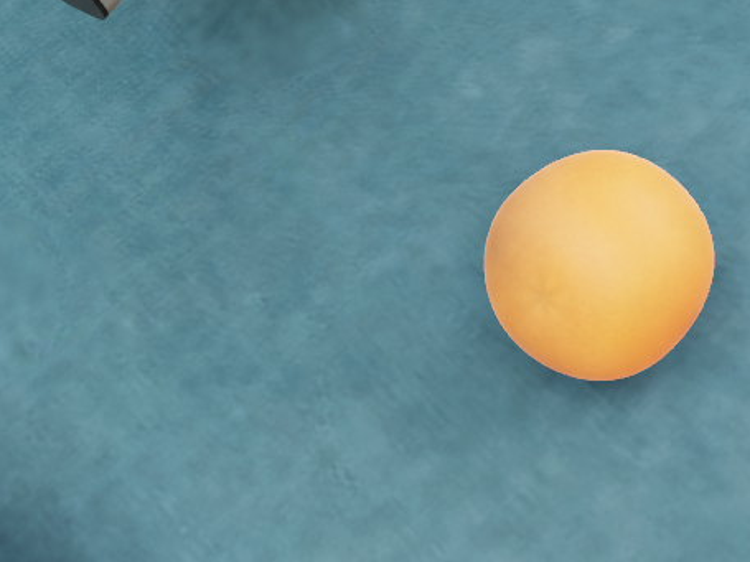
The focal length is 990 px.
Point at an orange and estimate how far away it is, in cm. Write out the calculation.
Position in the image: (567, 299)
Opposite edges: (517, 345), (678, 184)
Size in pixels = √((678 − 517)² + (345 − 184)²) = 228 px
Physical size ≈ 7.4 cm
Depth = focal length × physical size ÷ size in pixels = 990 × 7.4 ÷ 228 = 32.1 cm
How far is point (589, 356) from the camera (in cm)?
32.0
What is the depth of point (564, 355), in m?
0.323
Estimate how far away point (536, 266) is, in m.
0.314
